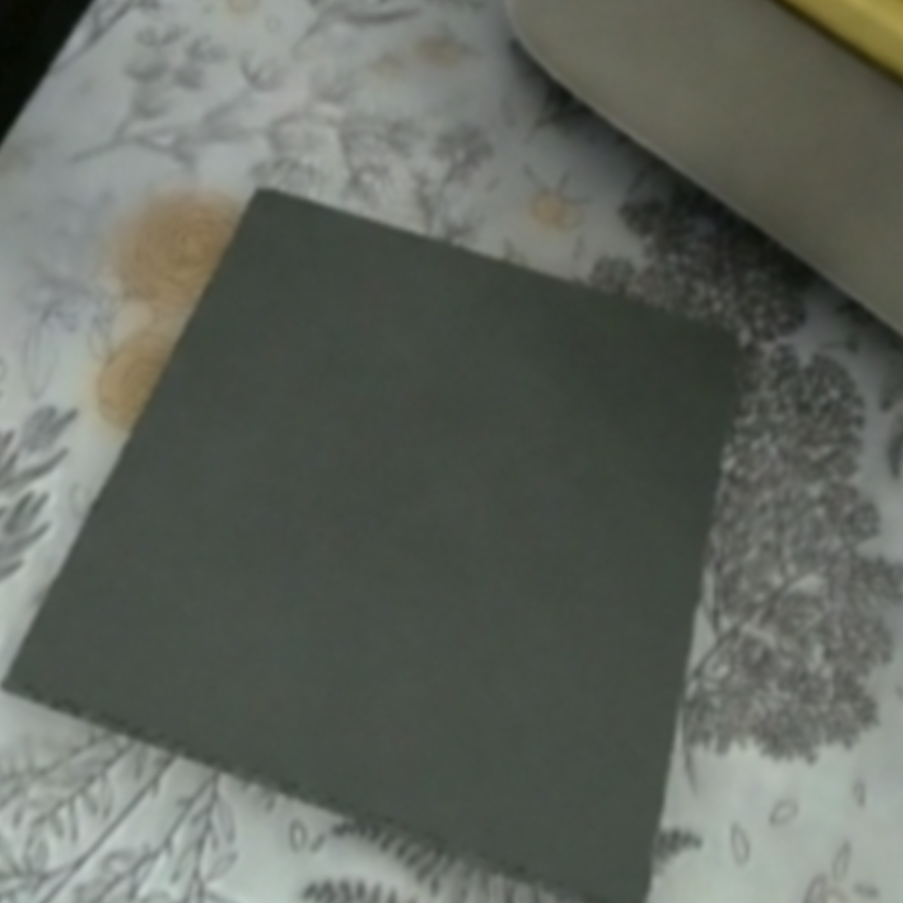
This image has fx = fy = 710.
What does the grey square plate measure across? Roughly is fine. I'd estimate 13 centimetres.
